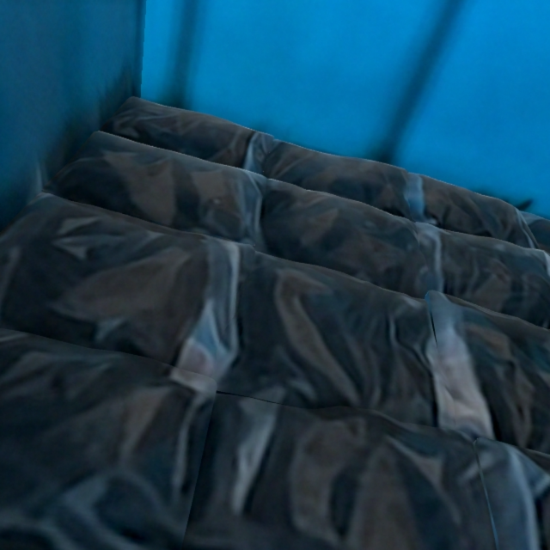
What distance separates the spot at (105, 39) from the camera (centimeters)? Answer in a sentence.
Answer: It's 19.1 cm away.
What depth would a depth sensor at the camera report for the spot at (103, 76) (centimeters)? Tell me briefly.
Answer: Maybe 20.0 cm.
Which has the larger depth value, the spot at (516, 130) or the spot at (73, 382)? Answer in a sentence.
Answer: The spot at (516, 130) is the more distant one.
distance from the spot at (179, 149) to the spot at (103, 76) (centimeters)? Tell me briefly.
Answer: Just about 4.3 cm.
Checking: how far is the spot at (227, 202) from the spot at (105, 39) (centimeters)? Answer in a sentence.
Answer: The distance is about 8.6 cm.
